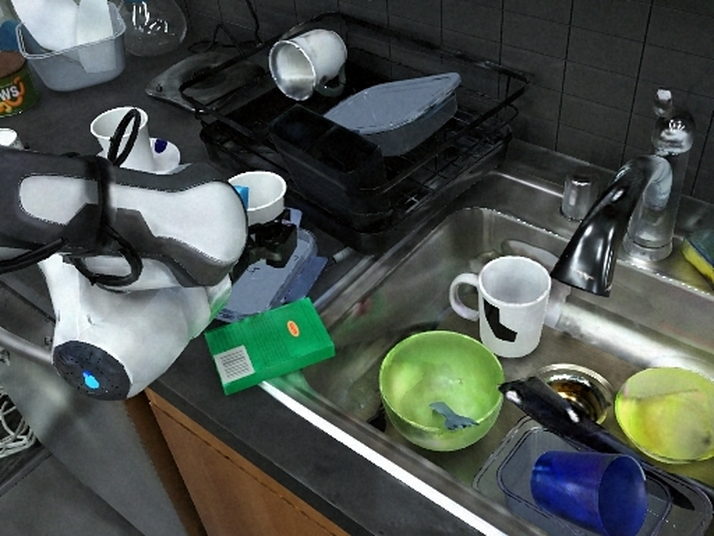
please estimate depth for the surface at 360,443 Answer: About 74.8 centimetres.
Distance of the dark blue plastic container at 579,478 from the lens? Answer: About 71.9 centimetres.
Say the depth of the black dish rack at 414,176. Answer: About 104.2 centimetres.
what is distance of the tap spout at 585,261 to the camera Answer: About 66.7 centimetres.
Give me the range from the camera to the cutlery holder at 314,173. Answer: About 89.1 centimetres.
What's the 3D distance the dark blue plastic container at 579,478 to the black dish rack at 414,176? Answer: About 47.7 centimetres.
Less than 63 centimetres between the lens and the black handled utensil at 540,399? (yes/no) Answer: No.
